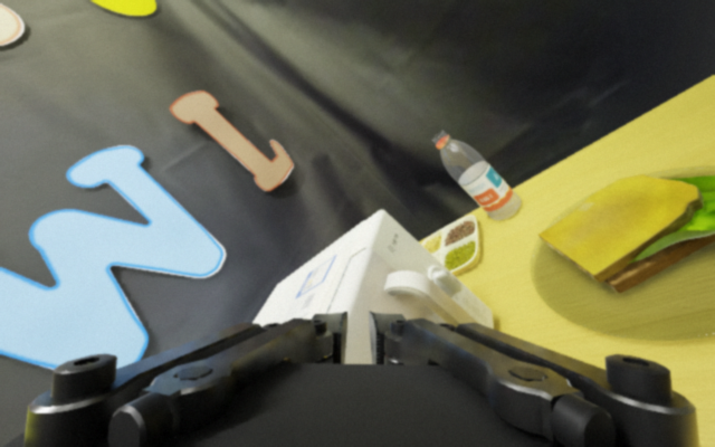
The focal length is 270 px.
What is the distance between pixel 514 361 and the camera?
46 mm

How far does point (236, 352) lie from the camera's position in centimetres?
5.1

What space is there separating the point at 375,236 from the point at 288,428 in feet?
0.889

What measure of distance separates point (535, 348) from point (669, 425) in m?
0.021

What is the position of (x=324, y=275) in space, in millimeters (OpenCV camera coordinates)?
(-40, 63, 328)

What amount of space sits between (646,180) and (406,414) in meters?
0.462

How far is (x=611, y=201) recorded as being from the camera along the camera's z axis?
13.77 inches

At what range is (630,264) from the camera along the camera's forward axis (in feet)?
0.991

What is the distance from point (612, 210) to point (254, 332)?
444 millimetres

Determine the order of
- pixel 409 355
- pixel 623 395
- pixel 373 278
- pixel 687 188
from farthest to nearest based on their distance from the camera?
pixel 687 188, pixel 373 278, pixel 409 355, pixel 623 395

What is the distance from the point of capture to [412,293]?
0.259 meters

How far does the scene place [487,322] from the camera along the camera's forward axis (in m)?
0.375

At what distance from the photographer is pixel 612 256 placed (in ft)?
0.985

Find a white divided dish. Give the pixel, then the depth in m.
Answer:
[439, 255], 0.614 m

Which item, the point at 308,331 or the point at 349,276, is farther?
the point at 349,276

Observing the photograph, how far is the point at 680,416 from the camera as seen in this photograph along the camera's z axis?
32mm

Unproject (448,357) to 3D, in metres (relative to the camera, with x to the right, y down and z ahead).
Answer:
(0.019, 0.028, 0.056)

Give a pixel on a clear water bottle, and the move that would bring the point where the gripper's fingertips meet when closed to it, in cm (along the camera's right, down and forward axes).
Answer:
(484, 183), offset (24.1, -12.8, 36.3)

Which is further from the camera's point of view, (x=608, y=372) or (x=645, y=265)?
(x=645, y=265)
